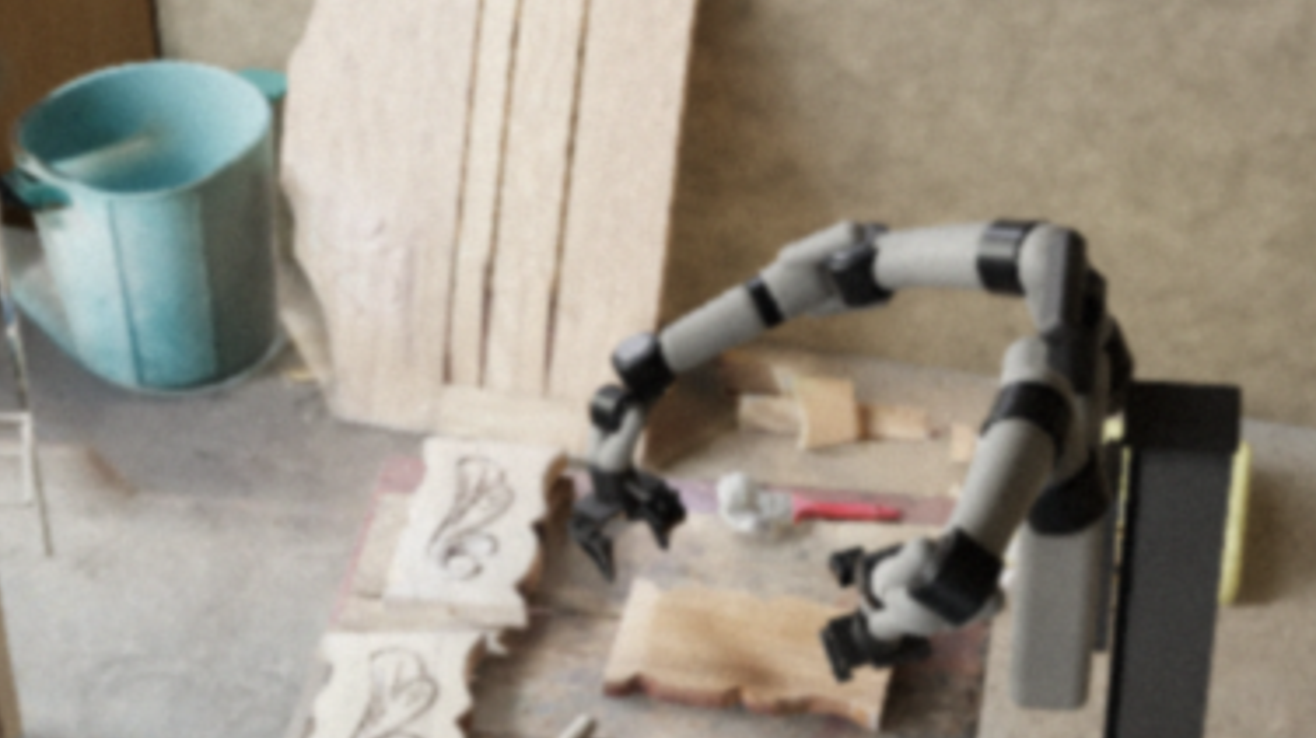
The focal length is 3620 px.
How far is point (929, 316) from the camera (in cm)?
609.3
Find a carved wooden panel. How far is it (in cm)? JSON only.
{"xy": [484, 519], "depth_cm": 446.1}
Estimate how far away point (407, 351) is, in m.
6.030
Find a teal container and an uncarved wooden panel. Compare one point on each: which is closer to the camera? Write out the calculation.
Teal container: at (166, 295), depth ≈ 602.3 cm
Uncarved wooden panel: at (691, 659), depth ≈ 429.6 cm
Depths: 429.6 < 602.3
Closer: uncarved wooden panel
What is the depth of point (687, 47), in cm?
574.9
